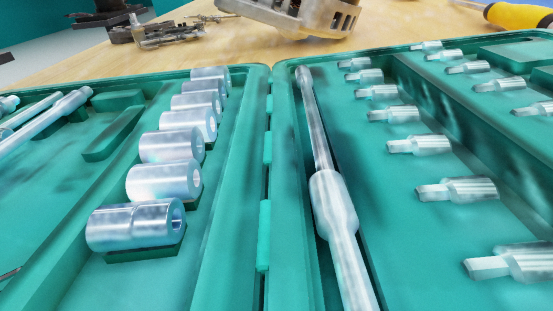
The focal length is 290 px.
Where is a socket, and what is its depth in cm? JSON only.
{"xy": [161, 225], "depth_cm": 7.5}
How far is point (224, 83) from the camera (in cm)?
17.4
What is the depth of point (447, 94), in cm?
13.3
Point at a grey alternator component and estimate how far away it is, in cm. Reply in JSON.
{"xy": [267, 7], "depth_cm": 27.8}
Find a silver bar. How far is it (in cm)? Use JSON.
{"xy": [359, 287], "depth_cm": 5.6}
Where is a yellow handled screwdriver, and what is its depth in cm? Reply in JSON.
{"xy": [514, 17], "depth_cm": 26.7}
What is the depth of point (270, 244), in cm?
6.6
